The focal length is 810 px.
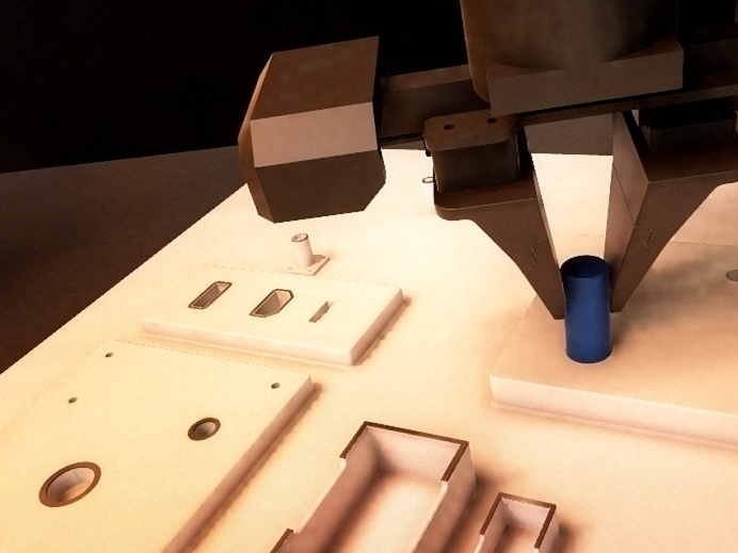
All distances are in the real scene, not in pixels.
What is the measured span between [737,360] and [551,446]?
70 millimetres

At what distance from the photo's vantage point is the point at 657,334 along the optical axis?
288mm

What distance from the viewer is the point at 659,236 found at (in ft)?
0.77

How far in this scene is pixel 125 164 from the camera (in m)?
0.62

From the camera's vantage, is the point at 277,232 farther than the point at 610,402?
Yes

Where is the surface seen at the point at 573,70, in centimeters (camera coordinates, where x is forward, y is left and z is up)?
(19.9, -5.1, 5.1)

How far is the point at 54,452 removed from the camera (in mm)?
313

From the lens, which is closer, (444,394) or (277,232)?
(444,394)

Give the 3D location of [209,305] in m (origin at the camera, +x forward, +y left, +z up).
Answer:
(0.384, 0.074, -0.014)

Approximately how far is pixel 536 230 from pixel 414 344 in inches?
4.62

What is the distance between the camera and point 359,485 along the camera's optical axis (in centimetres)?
26.9

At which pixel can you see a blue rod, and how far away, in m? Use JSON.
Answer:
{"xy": [586, 315], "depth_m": 0.272}

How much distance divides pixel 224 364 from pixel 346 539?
10.9 centimetres

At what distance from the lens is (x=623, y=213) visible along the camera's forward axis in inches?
9.70

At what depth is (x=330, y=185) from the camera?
221mm

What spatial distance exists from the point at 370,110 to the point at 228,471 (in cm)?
14.0

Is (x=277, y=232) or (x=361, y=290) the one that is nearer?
(x=361, y=290)

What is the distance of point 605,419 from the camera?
10.72 inches
